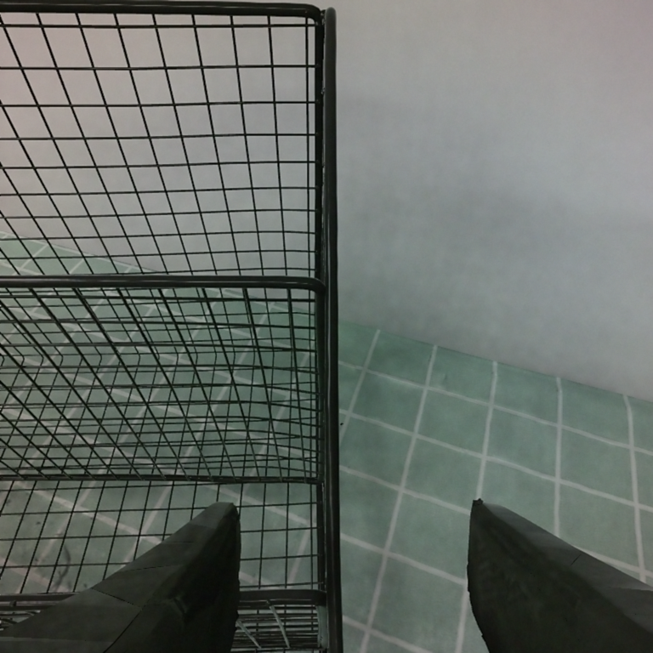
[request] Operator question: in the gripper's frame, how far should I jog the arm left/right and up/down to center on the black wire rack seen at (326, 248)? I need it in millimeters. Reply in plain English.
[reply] The in-plane displacement from the gripper axis to the black wire rack seen at (326, 248) amounts to 6 mm to the left and 66 mm up.
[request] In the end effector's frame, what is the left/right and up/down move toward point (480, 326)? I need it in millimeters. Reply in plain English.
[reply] The in-plane displacement from the gripper axis to point (480, 326) amounts to 107 mm to the right and 27 mm up.
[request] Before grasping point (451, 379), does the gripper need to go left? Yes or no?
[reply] No.
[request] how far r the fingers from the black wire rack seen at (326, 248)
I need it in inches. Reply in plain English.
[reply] The black wire rack seen at (326, 248) sits 3.1 in from the gripper's fingertips.
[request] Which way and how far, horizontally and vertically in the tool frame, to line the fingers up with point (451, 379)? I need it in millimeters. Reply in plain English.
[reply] Aligning the claw with point (451, 379) in the tool frame takes 88 mm to the right and 13 mm down.
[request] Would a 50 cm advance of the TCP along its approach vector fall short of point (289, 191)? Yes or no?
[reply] No.
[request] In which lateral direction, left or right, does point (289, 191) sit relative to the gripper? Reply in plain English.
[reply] Measured against the claw, point (289, 191) lies left.
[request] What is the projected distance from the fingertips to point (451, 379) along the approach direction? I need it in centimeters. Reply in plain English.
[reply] Point (451, 379) lies ahead of the gripper tips, along the gripper axis, by 23.7 cm.
